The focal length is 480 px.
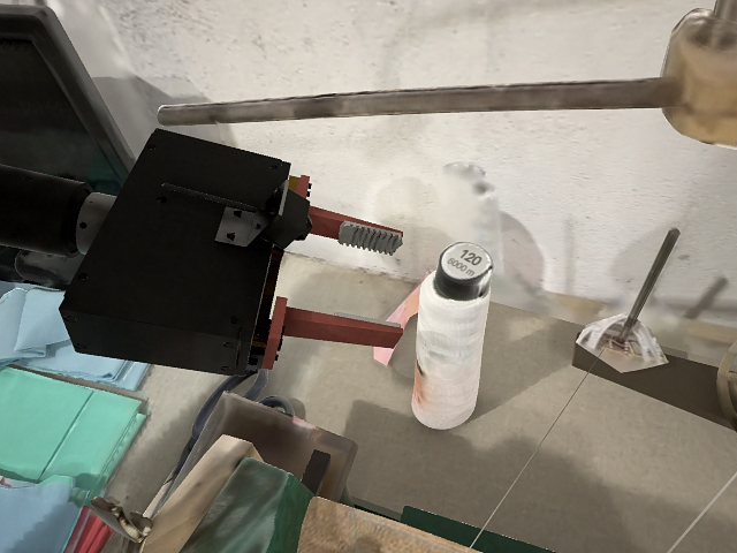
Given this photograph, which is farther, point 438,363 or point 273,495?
point 438,363

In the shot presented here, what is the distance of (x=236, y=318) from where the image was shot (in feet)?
0.806

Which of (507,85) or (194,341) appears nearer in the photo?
(507,85)

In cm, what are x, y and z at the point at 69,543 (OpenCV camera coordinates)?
(-23.3, 20.8, 38.5)

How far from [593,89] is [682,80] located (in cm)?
1.9

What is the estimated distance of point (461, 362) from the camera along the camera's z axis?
34.7cm

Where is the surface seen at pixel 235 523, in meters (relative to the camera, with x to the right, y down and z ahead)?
(-0.049, 0.091, 0.180)

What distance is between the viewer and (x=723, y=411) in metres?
0.369

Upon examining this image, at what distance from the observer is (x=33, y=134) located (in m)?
0.426

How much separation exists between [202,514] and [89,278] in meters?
0.126

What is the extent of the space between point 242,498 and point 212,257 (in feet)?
0.417

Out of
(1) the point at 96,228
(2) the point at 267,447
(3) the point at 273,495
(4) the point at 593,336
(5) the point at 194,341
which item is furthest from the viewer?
(4) the point at 593,336

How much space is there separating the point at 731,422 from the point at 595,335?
114 millimetres

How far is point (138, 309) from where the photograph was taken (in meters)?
0.235

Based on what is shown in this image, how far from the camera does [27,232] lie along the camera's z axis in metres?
0.260

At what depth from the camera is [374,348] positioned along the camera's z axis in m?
0.479

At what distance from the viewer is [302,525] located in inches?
7.91

